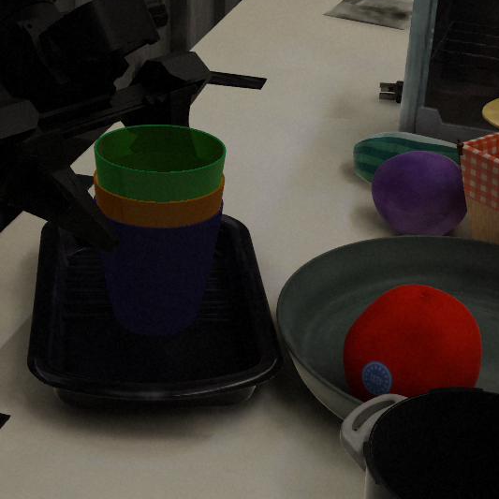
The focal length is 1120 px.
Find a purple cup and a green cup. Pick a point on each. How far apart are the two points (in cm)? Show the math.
Purple cup: pixel (160, 261), depth ≈ 65.4 cm
Green cup: pixel (166, 156), depth ≈ 70.3 cm
Difference in the image plane ≈ 6.3 cm
Depth difference = 70.3 - 65.4 = 4.9 cm
Total distance = √(difference in the image plane² + depth difference²) = √(6.3² + 4.9²) = 8.0 cm
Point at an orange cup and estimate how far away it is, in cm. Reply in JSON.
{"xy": [122, 207], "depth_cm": 64.1}
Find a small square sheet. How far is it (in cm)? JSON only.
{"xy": [381, 8], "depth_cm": 152.3}
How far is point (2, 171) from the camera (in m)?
0.637
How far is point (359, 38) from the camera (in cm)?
143.4
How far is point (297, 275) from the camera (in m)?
0.773
